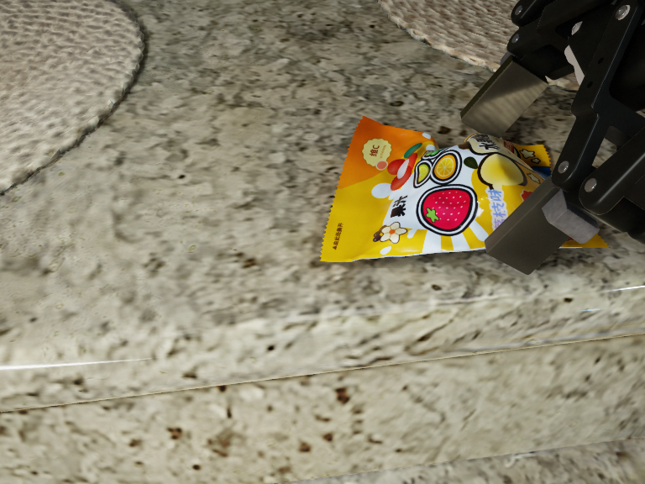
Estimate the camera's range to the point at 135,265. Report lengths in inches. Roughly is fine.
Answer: 13 inches.
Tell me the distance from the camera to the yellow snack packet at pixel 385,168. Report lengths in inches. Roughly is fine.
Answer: 13 inches.
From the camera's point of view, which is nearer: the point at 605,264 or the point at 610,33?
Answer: The point at 610,33.
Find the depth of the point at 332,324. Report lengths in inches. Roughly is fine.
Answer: 11 inches.
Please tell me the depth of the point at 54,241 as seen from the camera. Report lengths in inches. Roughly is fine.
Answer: 13 inches.
